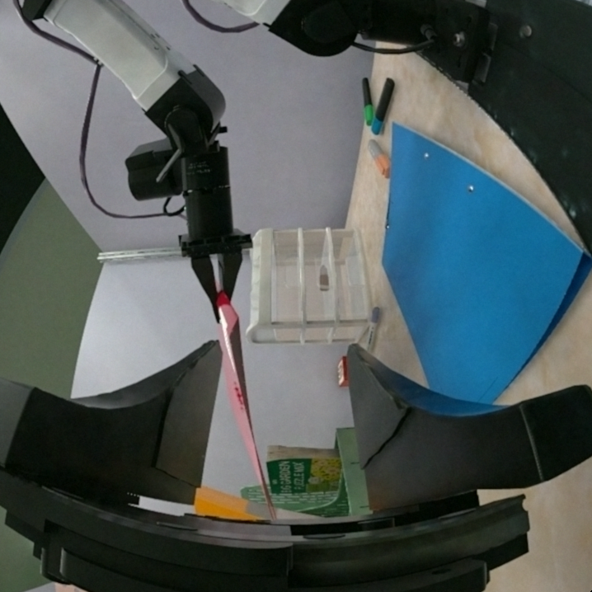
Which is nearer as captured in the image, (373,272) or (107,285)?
(373,272)

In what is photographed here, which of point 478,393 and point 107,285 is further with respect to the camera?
point 107,285

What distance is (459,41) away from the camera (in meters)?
0.131

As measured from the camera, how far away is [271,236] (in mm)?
642

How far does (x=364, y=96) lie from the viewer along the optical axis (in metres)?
0.443

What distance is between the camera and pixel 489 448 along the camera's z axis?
0.038 m

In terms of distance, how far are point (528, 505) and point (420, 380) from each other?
220 mm

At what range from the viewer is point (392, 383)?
0.299ft

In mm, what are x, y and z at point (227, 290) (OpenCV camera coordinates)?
(-75, -6, 319)

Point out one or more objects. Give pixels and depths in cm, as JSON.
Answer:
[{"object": "blue folder", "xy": [459, 243], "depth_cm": 22.3}, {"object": "black marker", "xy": [389, 82], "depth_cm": 32.8}, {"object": "red folder", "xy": [227, 331], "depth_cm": 20.4}, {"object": "white plastic bin", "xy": [317, 274], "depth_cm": 60.2}]

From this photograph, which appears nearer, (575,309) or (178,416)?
(178,416)

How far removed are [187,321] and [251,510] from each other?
68.1 cm

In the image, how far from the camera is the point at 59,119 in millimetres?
482

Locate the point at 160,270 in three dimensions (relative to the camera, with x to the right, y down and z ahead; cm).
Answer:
(-49.8, -9.5, 99.4)

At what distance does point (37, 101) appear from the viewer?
410 millimetres

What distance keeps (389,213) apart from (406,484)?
1.298 ft

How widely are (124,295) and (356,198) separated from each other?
85.4 centimetres

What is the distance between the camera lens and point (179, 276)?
979mm
